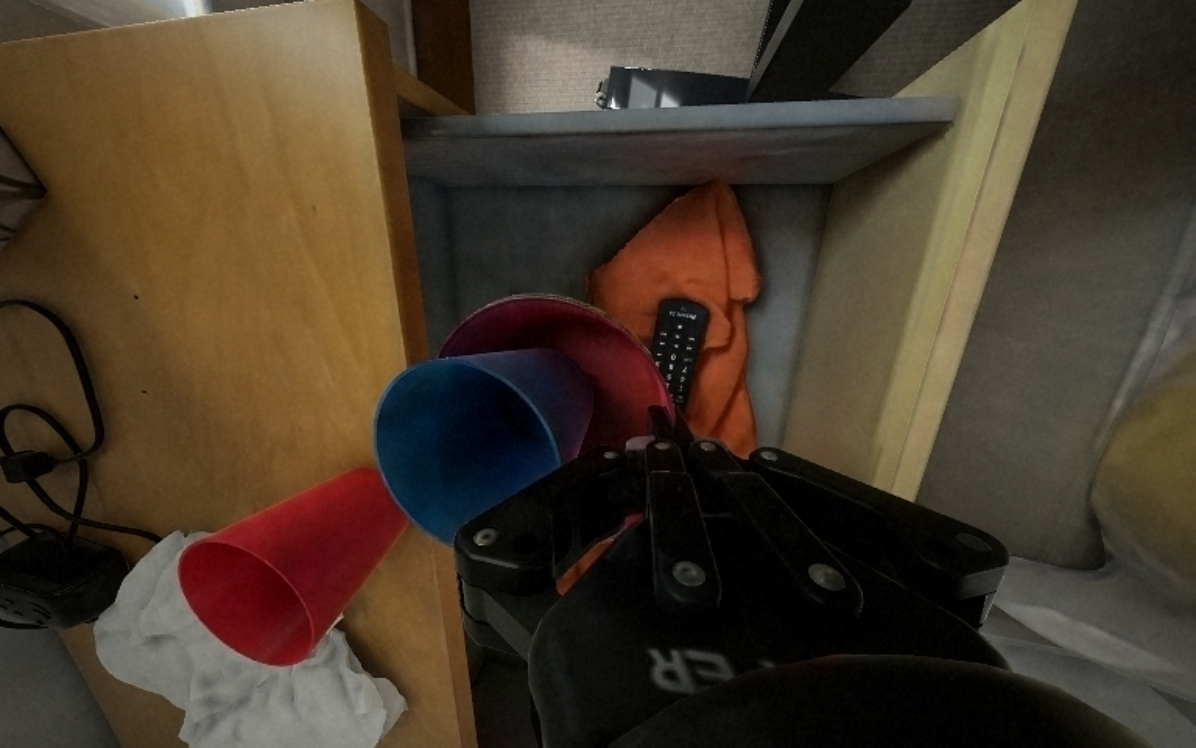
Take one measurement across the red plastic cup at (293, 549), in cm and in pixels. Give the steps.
Actual size ≈ 6.9 cm
Endpoints: (272, 506), (330, 627)
Size in pixels = √((330 − 272)² + (627 − 506)²) = 134 px
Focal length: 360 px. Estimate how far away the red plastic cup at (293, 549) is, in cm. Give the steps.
Distance = focal length × actual size / size in pixels = 360 × 6.9 / 134 = 18.5 cm
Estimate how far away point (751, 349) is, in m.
0.392
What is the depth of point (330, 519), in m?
0.192
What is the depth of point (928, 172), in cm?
21.4
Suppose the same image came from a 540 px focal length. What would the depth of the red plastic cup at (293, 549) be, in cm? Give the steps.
Distance = focal length × actual size / size in pixels = 540 × 6.9 / 134 = 27.8 cm
